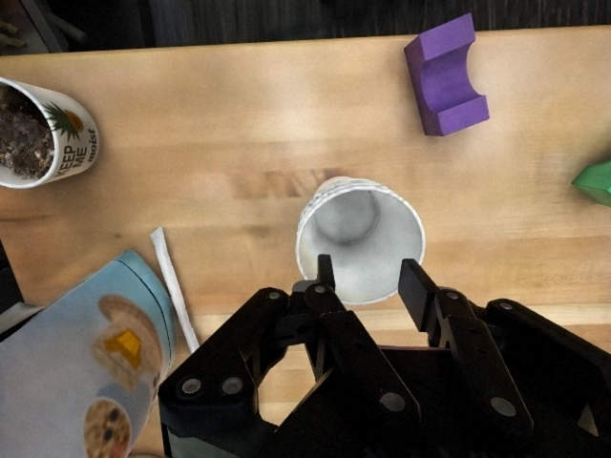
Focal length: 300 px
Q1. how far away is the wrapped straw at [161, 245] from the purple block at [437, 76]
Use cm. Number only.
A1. 29.4

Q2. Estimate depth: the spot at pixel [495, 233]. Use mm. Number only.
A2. 299

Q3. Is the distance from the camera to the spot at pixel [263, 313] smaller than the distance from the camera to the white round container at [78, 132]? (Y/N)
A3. Y

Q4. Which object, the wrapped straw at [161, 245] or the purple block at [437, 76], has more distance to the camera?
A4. wrapped straw

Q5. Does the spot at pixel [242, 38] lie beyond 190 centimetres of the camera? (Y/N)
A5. N

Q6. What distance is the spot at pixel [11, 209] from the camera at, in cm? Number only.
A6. 30.0

